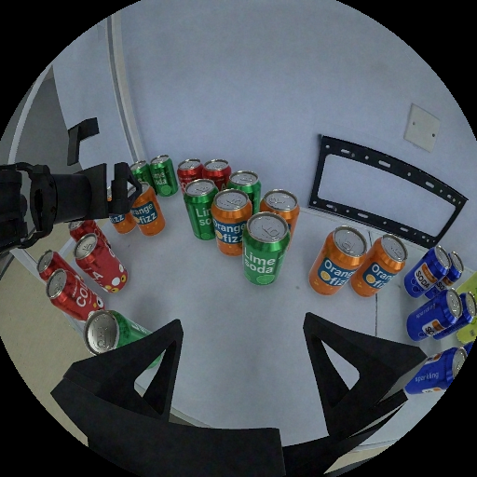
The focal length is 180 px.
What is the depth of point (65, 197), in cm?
11.7
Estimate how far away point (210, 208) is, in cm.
30.1
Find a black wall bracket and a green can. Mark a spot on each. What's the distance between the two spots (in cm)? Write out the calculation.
Black wall bracket: at (418, 178), depth ≈ 24.5 cm
Green can: at (269, 228), depth ≈ 22.7 cm
Gap in the image plane ≈ 40.6 cm
Depth gap = 24.5 − 22.7 = 1.8 cm
Straight-line distance = √(gap in the image plane² + depth gap²) = √(40.6² + 1.8²) = 40.6 cm
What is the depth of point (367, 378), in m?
0.04
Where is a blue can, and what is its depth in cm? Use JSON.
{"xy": [421, 320], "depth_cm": 16.2}
